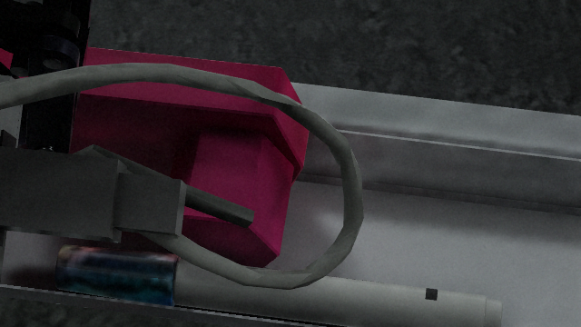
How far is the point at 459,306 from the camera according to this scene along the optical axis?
1.598 ft

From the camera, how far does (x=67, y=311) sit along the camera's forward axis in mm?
1435

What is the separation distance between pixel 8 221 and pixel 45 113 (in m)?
0.13

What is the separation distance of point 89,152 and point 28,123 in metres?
0.12

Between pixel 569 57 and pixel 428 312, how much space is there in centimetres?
130.9

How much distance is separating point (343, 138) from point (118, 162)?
4.5cm

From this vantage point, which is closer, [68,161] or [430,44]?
[68,161]

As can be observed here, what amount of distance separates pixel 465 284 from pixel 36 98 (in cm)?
28.0

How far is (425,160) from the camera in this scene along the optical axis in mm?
540

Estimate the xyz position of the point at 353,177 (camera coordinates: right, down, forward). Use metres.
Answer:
(0.013, 0.003, 0.326)

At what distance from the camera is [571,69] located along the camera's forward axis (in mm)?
1744

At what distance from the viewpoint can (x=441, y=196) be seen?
0.55m

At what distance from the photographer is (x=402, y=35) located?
1.78 m

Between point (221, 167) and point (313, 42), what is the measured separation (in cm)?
127.6

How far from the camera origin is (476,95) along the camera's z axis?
1701 millimetres

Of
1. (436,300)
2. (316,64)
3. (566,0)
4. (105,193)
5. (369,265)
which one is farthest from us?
(566,0)

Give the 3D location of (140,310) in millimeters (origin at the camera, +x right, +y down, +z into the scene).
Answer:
(-46, 45, 497)

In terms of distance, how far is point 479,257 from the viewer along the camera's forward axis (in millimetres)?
525

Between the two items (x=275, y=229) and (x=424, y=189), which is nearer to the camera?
(x=275, y=229)

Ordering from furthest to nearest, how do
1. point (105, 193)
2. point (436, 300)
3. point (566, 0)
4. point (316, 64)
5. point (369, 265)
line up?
point (566, 0) → point (316, 64) → point (369, 265) → point (436, 300) → point (105, 193)

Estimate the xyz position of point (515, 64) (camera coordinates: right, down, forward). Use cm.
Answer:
(24.0, -10.5, 174.6)

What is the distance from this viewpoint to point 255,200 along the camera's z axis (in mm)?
492

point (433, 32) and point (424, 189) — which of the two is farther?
point (433, 32)
